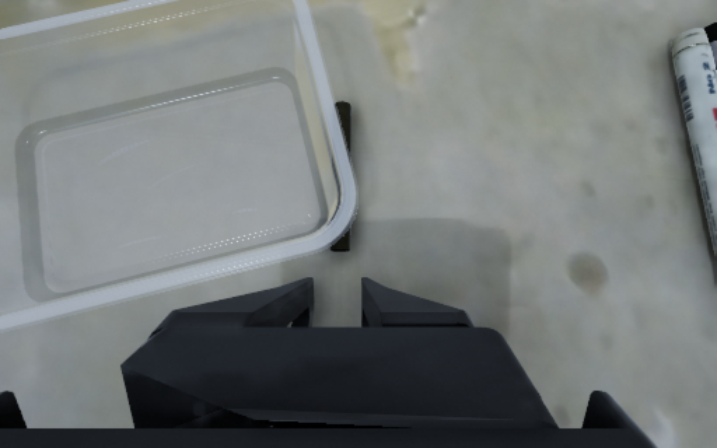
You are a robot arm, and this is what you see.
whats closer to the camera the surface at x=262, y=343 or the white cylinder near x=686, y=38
Should be the surface at x=262, y=343.
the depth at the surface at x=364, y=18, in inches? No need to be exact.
Approximately 8 in.
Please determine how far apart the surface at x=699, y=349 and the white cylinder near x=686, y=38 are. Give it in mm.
About 152 mm.
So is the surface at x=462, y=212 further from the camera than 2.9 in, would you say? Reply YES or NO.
YES.
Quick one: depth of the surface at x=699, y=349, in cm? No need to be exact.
16 cm, roughly.
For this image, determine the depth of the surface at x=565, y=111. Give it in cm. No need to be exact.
Roughly 19 cm.
